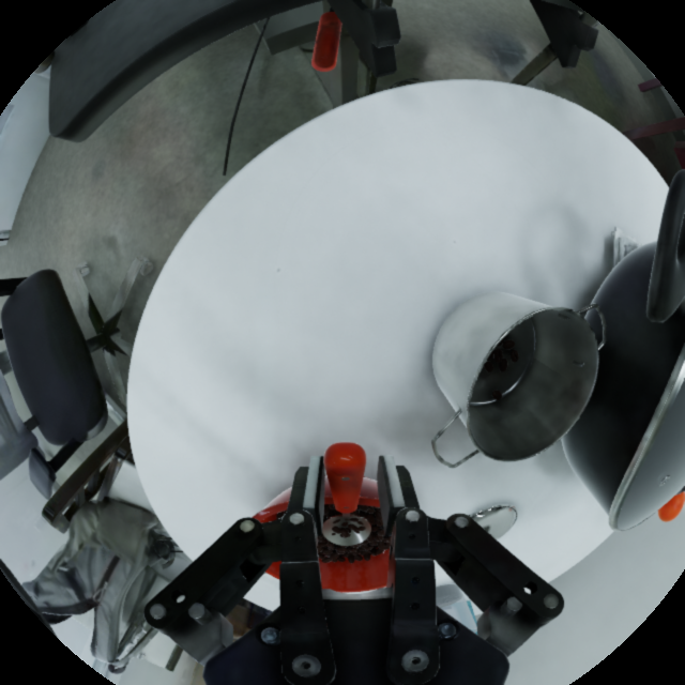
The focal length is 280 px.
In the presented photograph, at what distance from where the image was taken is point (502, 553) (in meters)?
0.067

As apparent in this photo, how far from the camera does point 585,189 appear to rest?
145 millimetres

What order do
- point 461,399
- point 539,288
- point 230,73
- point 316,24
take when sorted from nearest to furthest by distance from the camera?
point 461,399 → point 539,288 → point 316,24 → point 230,73

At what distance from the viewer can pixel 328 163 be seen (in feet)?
0.491

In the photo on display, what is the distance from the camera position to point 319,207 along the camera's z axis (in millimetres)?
159

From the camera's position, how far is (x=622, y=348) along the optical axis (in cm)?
11.2

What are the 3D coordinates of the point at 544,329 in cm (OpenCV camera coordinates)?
(14.4, -1.0, 16.7)

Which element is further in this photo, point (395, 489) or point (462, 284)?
point (462, 284)

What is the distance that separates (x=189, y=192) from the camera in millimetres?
799

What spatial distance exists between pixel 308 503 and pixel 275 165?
0.184 m

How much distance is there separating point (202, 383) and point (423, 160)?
0.220 m

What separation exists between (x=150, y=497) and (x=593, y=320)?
0.458 meters

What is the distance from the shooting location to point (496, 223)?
159 millimetres

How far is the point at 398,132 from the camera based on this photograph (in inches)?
5.60

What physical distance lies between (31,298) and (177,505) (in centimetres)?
75.5

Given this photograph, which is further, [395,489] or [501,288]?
[501,288]

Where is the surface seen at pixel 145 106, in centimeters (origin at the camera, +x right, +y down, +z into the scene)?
(-80.6, -96.3, 66.1)
